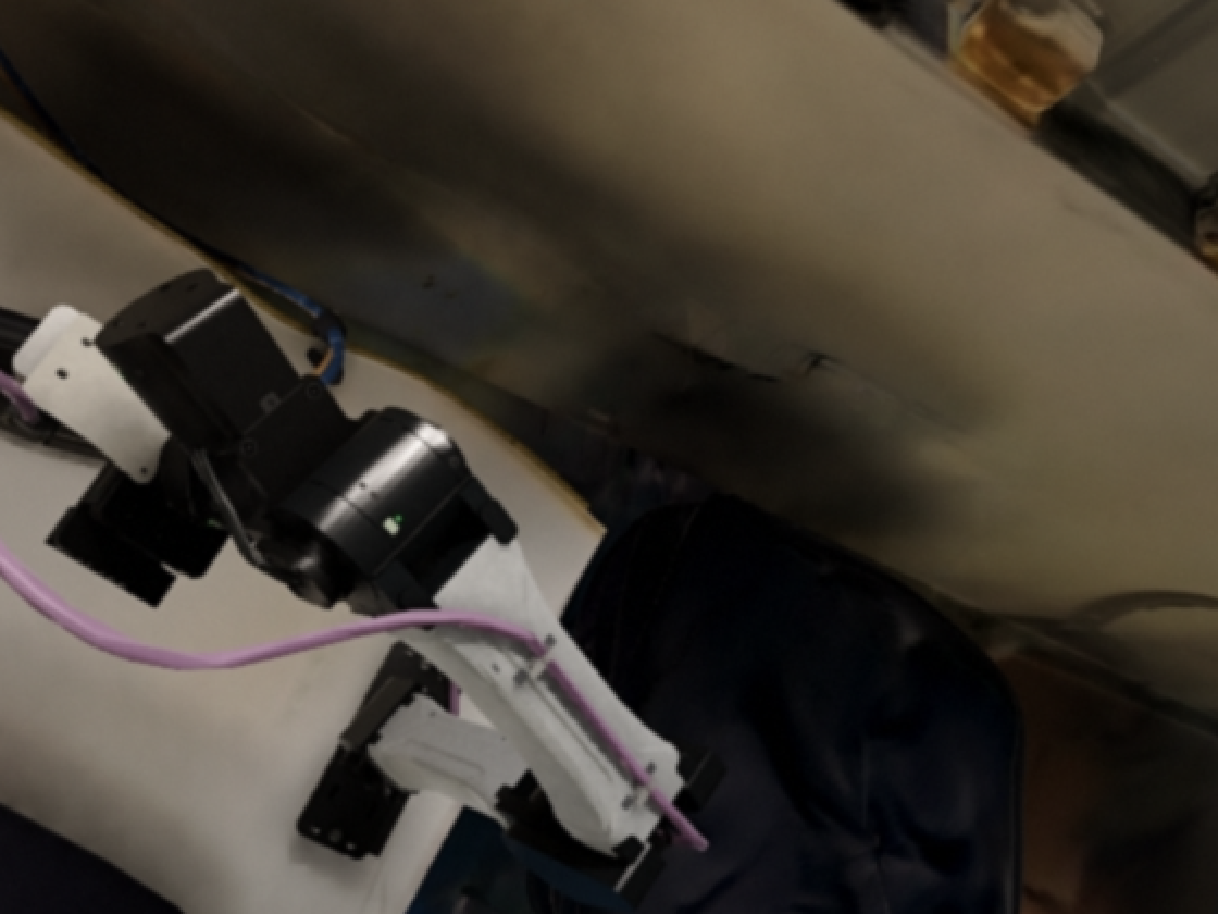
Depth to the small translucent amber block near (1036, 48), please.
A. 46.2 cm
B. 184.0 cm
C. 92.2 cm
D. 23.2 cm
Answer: C.
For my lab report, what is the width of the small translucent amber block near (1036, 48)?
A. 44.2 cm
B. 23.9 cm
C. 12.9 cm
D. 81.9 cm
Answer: C.
